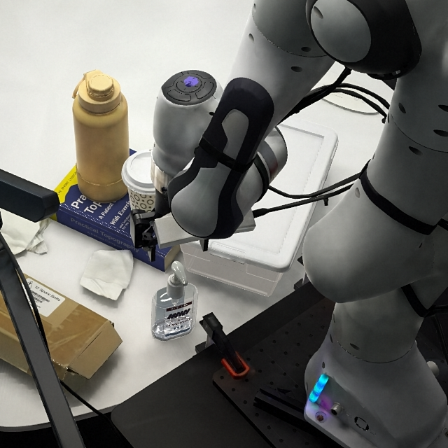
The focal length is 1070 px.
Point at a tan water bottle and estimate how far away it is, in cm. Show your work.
Position in the image: (92, 134)
Endpoints: (75, 149), (129, 146)
Size in pixels = sqrt((129 - 75)**2 + (149 - 146)**2) = 54 px
Actual size ~ 9.0 cm
Depth = focal length * actual size / size in pixels = 1070 * 9.0 / 54 = 178.3 cm
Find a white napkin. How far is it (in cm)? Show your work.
Position in the image: (115, 262)
Endpoints: (88, 261), (130, 279)
Size in pixels = sqrt((130 - 88)**2 + (279 - 261)**2) = 46 px
Actual size ~ 8.1 cm
Depth = focal length * actual size / size in pixels = 1070 * 8.1 / 46 = 188.4 cm
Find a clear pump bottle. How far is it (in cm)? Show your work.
Position in the image: (166, 322)
Endpoints: (151, 300), (197, 302)
Size in pixels = sqrt((197 - 151)**2 + (302 - 300)**2) = 46 px
Actual size ~ 7.5 cm
Depth = focal length * actual size / size in pixels = 1070 * 7.5 / 46 = 174.5 cm
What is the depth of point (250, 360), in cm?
155.5
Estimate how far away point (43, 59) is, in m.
2.142
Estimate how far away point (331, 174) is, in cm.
200.4
